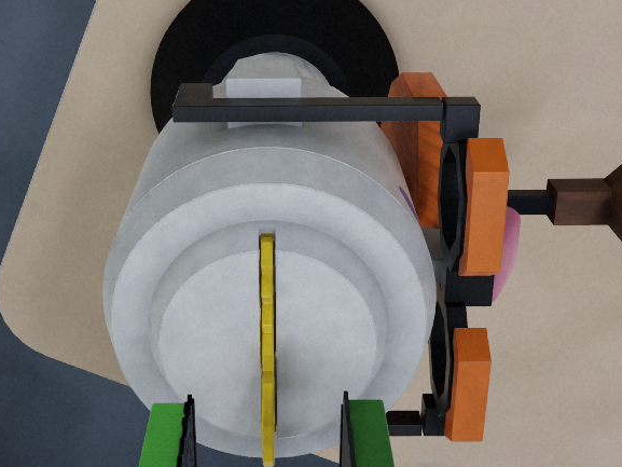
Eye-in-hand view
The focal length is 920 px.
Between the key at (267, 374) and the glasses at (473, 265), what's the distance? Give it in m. ~0.053 meters
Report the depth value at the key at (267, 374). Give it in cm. ~19.9 centimeters
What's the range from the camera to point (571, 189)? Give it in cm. ~27.5 centimeters
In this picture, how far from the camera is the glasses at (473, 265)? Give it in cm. ~21.0 centimeters
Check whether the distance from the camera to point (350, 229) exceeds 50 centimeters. no
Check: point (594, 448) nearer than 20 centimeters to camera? no
